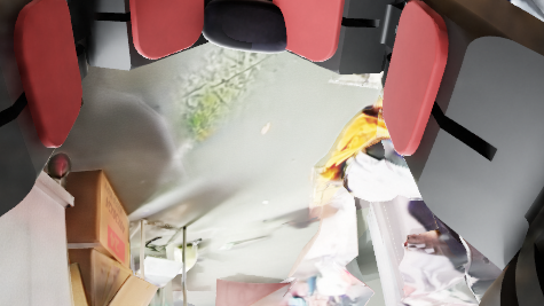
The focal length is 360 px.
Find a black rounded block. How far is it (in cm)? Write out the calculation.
Location: (265, 31)
Edges: (203, 19), (286, 28)
Span in pixels = sqrt((286 - 203)**2 + (28 - 19)**2) = 83 px
Physical span ~ 3.0 cm
Depth = focal length * physical span / span in pixels = 360 * 3.0 / 83 = 13.0 cm
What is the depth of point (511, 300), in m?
0.042
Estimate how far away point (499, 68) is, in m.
0.049
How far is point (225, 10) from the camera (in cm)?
12.4
